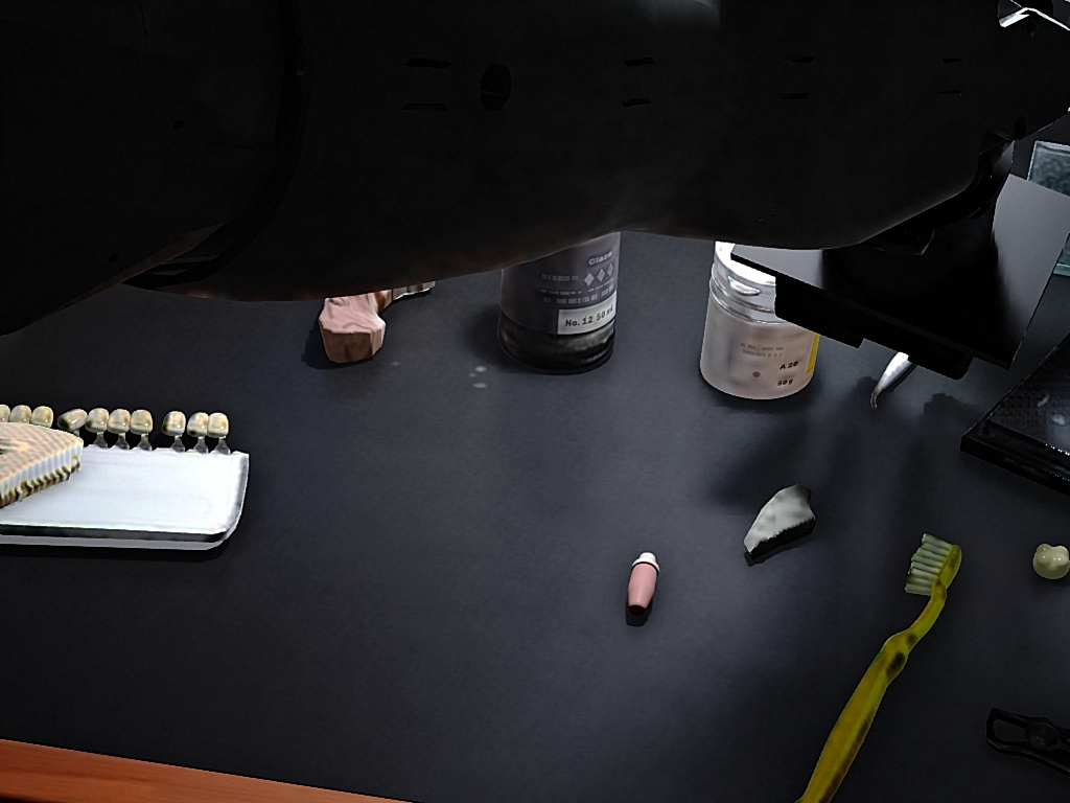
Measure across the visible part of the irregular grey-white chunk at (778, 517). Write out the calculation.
Real size ≈ 1.6 cm
Edge pixels: (770, 499), (789, 542)
Apparent size = √((789 - 770)² + (542 - 499)²) = 47 px
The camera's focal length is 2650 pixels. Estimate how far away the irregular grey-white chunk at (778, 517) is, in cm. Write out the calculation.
Distance = focal length × real size / apparent size = 2650 × 1.6 / 47 = 90.2 cm
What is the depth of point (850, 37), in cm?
67.0
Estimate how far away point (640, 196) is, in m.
0.624
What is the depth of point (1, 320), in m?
0.496
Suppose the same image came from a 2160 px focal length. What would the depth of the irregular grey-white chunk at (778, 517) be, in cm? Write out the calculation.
Distance = focal length × real size / apparent size = 2160 × 1.6 / 47 = 73.5 cm
